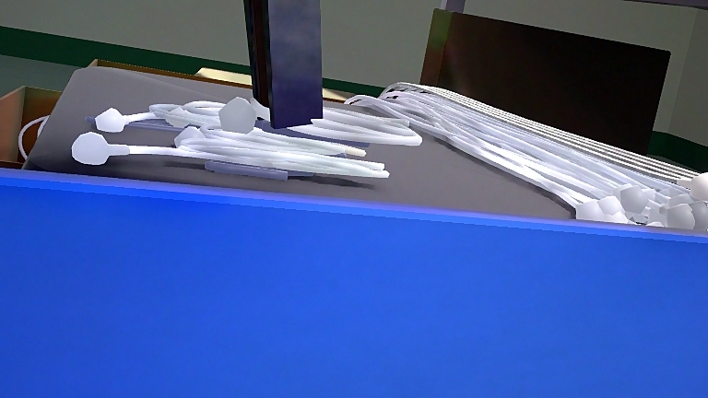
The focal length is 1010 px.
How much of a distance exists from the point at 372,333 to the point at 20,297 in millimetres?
116

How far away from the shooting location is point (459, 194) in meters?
0.55

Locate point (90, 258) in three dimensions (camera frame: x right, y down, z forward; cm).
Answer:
(-7.9, 1.8, 30.4)

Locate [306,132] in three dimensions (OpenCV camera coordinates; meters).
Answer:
(-0.020, -0.028, 0.418)

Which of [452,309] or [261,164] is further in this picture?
[261,164]

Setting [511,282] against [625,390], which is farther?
[625,390]

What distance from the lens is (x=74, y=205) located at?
30.1cm

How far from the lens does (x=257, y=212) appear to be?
324mm

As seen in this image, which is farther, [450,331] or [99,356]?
[450,331]

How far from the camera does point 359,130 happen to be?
16.67 inches

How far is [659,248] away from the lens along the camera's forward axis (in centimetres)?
39.0

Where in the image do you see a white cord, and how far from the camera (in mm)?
[696, 190], 510 mm

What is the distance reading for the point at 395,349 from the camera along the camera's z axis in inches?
13.72

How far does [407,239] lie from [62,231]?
11.5cm

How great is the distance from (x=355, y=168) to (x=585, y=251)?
0.529 feet

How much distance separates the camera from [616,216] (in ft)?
1.75

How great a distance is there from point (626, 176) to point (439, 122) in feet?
0.71

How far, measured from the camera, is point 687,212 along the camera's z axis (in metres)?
0.50
